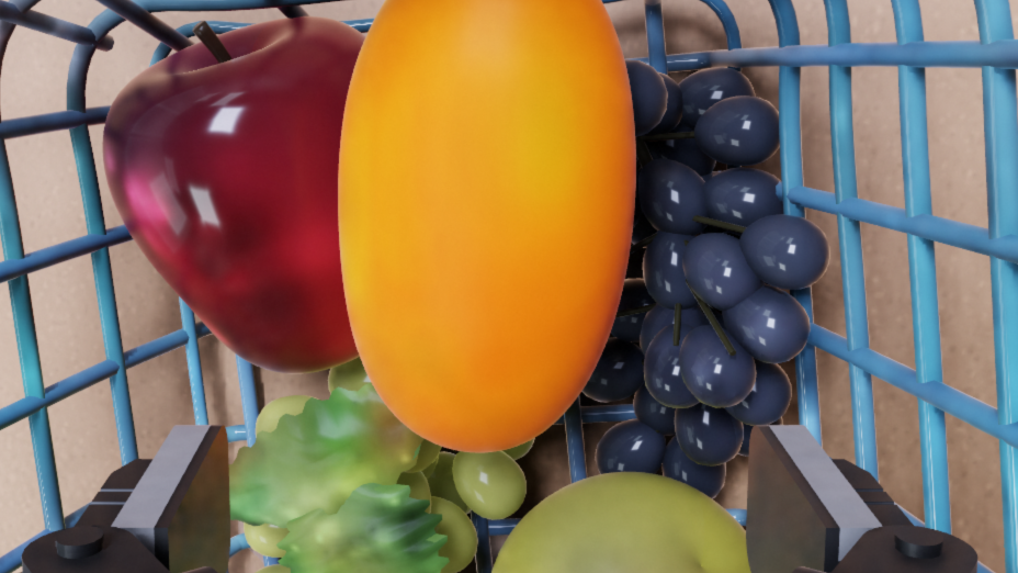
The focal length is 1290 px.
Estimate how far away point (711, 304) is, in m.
0.28
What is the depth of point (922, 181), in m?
0.23
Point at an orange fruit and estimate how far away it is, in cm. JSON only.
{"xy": [486, 97], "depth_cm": 22.9}
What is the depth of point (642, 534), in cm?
28.5
